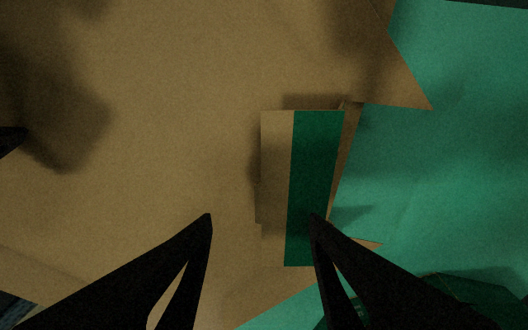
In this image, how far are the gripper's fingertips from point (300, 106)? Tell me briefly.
About 8.0 cm from point (300, 106).
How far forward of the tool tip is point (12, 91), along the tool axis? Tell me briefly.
5.1 cm forward.
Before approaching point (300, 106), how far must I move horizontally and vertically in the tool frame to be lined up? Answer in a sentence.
It's 2.7 cm right and 5.5 cm up.
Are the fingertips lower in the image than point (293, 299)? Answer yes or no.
No.
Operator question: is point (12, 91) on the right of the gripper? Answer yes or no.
no
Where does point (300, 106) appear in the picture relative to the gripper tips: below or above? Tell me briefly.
In the picture, point (300, 106) is above the gripper tips.
